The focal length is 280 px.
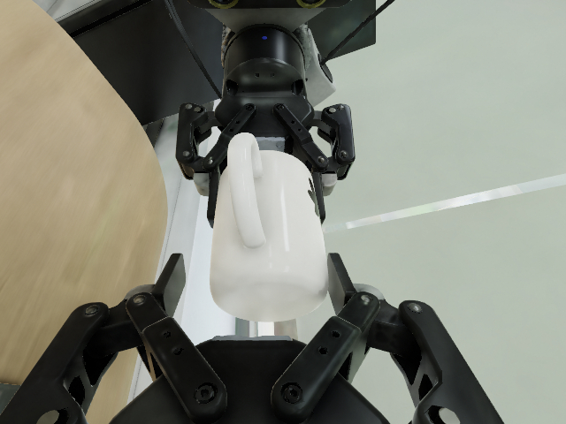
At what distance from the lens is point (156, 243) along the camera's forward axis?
53.5 centimetres

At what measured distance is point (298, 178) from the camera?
0.585 ft

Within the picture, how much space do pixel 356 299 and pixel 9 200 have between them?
389mm

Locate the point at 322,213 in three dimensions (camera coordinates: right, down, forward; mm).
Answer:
(26, 1, 192)

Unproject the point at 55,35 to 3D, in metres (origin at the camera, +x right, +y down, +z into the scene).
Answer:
(-0.356, -0.275, 0.410)

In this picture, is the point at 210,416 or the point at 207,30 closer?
the point at 210,416

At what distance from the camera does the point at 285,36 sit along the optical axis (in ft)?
0.782

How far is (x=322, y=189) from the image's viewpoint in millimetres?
202

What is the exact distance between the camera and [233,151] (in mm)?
132

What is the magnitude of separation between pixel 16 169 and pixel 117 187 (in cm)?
15.6

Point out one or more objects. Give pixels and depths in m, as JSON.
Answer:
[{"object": "white mug", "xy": [284, 241], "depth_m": 0.141}]

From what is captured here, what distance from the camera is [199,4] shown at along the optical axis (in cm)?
20.2

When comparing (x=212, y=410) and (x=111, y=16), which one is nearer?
(x=212, y=410)

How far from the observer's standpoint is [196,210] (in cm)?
86.4

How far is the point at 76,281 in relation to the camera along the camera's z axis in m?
0.355

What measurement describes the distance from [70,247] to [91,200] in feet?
0.275

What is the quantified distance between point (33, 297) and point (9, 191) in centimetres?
12.5

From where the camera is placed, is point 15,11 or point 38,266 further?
point 15,11
